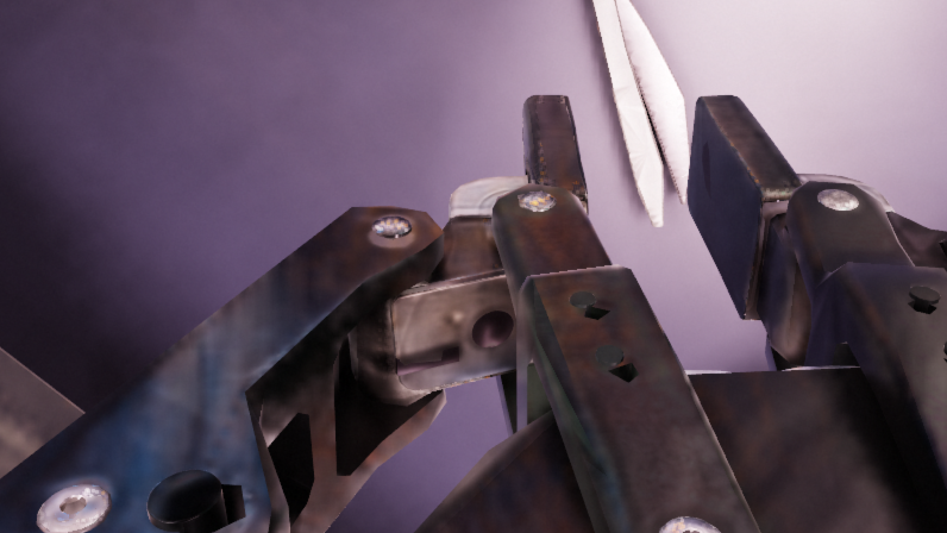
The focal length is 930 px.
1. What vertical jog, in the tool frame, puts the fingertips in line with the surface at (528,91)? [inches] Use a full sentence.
The TCP, moving up or down in the gripper frame to center on the surface at (528,91), needs to go 0.8 in down.
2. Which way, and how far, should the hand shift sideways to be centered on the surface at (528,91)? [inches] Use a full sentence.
I need to move sideways to line up with the surface at (528,91), and the move is 0.5 in to the left.
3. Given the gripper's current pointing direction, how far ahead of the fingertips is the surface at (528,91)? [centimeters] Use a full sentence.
Moving straight along its axis, the tool tip reaches the level of the surface at (528,91) after 8.1 cm.
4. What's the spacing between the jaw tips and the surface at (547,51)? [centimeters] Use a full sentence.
The separation between the fingertips and the surface at (547,51) measures 8.2 cm.
